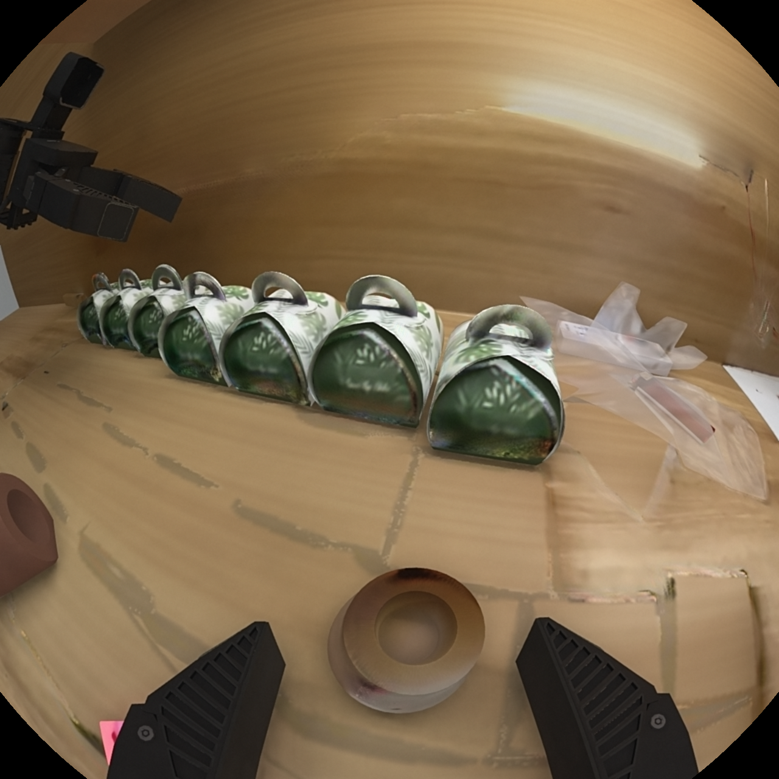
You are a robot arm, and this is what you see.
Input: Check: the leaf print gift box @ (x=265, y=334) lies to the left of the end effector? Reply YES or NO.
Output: YES.
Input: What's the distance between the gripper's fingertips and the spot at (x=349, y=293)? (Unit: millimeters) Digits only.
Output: 167
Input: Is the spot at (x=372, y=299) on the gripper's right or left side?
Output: left
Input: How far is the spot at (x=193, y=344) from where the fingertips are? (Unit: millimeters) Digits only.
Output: 222
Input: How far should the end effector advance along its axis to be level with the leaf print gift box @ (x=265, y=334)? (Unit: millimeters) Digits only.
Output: 134
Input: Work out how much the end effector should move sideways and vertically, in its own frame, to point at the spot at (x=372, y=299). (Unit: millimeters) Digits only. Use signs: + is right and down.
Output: [-14, -103]
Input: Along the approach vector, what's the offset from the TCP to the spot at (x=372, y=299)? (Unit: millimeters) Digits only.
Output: 142
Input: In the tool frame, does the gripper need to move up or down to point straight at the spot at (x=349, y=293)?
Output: up
